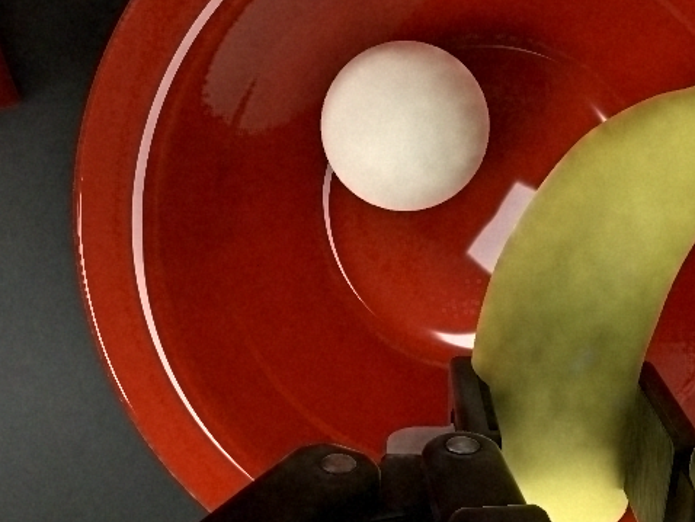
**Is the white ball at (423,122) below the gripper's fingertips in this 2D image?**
no

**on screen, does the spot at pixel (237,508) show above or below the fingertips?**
below

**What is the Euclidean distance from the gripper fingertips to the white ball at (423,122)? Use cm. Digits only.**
6.3

